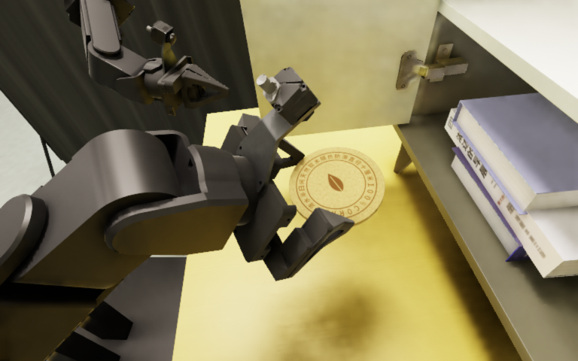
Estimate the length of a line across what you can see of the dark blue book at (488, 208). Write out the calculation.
Actual span ~ 16.6 cm
Opposite edges: (453, 147), (518, 260)
Span in the image = sqrt((518 - 453)**2 + (260 - 147)**2) = 130 px
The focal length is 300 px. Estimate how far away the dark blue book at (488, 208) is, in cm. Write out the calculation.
Distance from the camera = focal length * actual span / span in the image = 300 * 16.6 / 130 = 38.3 cm
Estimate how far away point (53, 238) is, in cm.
16.9
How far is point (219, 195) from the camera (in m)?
0.193
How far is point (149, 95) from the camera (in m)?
0.552
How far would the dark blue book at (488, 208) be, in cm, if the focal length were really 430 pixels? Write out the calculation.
Distance from the camera = focal length * actual span / span in the image = 430 * 16.6 / 130 = 54.9 cm
